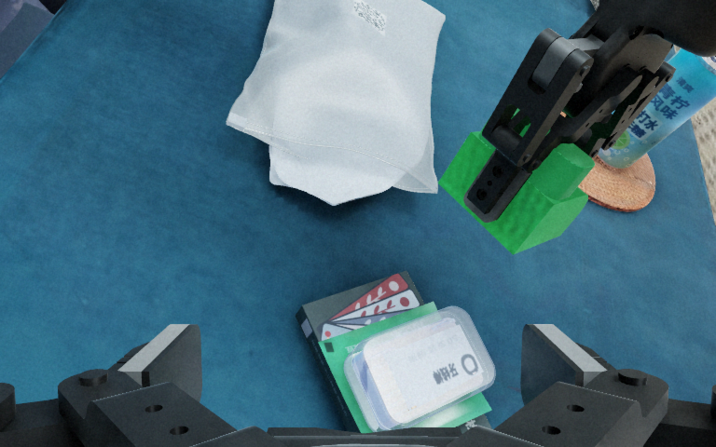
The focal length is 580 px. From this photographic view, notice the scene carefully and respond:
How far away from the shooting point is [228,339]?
389mm

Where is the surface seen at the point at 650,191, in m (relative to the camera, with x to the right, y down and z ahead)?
(0.327, -0.036, 0.644)

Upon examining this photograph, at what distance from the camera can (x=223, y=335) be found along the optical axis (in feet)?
1.27

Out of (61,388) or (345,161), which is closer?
(61,388)

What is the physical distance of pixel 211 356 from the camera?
37.9cm

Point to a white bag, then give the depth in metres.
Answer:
(318, 88), 0.473 metres

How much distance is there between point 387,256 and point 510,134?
0.22m

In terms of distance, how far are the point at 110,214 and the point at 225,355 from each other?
12.9 centimetres

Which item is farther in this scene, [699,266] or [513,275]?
[699,266]

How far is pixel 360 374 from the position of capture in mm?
369

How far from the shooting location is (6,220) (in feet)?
1.23

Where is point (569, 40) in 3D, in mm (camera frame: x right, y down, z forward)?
(93, -81, 253)

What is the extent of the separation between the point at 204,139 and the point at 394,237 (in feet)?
0.58

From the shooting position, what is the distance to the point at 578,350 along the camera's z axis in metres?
0.13

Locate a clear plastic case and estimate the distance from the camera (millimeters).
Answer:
[391, 359], 356 millimeters

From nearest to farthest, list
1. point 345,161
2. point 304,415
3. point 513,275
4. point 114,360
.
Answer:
1. point 114,360
2. point 304,415
3. point 345,161
4. point 513,275

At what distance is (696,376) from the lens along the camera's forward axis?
53.1 centimetres

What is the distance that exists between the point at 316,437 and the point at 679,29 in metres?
0.24

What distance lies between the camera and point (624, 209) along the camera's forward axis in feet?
2.01
